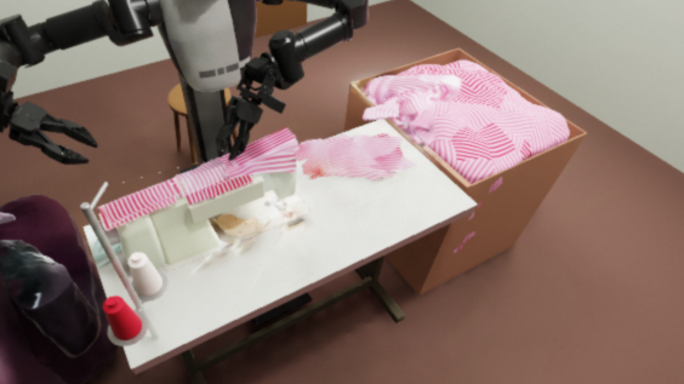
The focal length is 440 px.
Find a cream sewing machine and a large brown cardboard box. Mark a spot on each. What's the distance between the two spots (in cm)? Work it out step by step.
Cream sewing machine: at (189, 225), depth ~ 130.1 cm
Large brown cardboard box: at (514, 212), depth ~ 199.7 cm
Offset across the image ~ 130.8 cm
Depth offset = 199.7 - 130.1 = 69.6 cm
Total distance = sqrt(offset across the image**2 + depth offset**2) = sqrt(130.8**2 + 69.6**2) = 148.2 cm
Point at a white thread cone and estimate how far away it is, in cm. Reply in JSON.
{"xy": [141, 264], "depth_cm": 101.7}
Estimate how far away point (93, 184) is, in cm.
261.3
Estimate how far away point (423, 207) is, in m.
1.52
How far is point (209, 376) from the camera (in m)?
1.90
